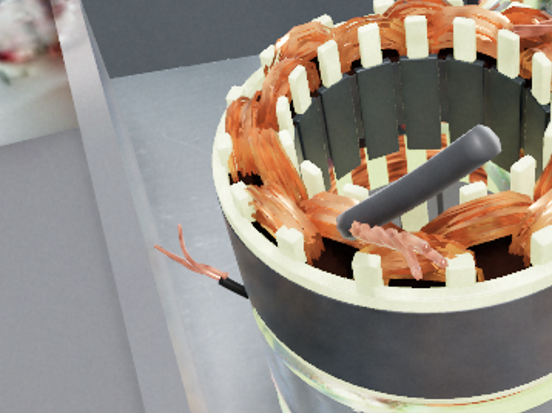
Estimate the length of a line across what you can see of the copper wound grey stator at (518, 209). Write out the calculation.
Actual size ≈ 10.2 cm
Edge pixels: (490, 10), (543, 382)
Apparent size = √((543 - 490)² + (382 - 10)²) = 376 px
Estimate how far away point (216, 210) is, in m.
0.441
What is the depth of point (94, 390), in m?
0.362
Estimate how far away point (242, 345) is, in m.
0.377
